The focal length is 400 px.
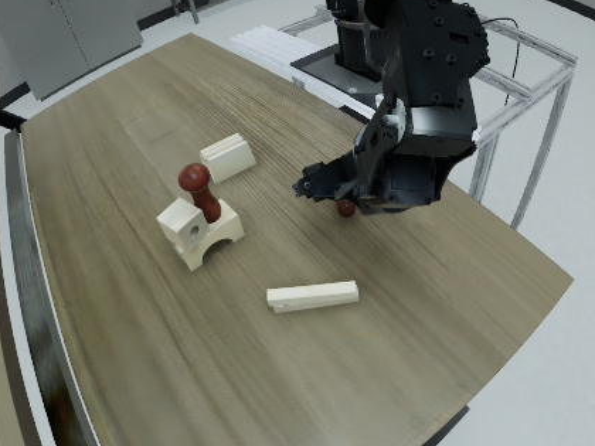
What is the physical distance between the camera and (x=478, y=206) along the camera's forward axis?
1.206ft

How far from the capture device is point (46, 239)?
41.2cm

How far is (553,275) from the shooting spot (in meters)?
0.31

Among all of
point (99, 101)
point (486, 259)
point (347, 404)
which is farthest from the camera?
point (99, 101)

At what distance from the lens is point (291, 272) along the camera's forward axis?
1.130 ft

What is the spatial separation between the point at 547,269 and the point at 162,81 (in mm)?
617

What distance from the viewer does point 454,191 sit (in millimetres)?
383

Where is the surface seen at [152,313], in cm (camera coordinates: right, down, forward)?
(-12.8, 8.0, 33.2)

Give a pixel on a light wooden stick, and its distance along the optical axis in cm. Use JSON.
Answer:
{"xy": [284, 299], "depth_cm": 30.5}

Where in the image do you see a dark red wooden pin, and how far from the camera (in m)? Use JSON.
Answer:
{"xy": [194, 176], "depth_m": 0.312}

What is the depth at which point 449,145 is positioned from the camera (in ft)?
0.57

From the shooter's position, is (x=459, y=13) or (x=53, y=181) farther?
(x=53, y=181)

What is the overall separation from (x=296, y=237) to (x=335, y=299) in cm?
8.2

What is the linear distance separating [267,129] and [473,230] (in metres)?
0.27

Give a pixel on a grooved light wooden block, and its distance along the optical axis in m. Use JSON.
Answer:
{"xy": [220, 162], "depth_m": 0.414}

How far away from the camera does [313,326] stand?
0.31 meters

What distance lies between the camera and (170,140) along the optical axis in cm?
49.9

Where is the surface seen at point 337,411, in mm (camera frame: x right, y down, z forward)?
(30, 133, 262)

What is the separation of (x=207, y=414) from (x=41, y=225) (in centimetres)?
33.2

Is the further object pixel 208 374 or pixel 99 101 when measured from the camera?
pixel 99 101
